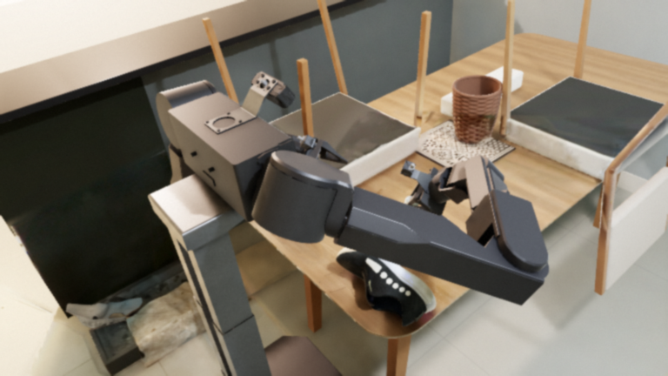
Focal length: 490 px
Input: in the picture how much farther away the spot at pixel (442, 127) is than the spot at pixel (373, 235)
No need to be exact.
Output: Roughly 1.1 m.
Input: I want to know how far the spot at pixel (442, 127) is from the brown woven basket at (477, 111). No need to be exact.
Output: Roughly 0.2 m.
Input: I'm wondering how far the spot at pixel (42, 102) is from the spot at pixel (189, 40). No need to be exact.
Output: Roughly 0.6 m.
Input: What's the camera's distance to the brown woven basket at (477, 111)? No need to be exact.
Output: Roughly 1.6 m.
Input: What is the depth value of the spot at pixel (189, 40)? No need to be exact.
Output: Roughly 2.0 m.
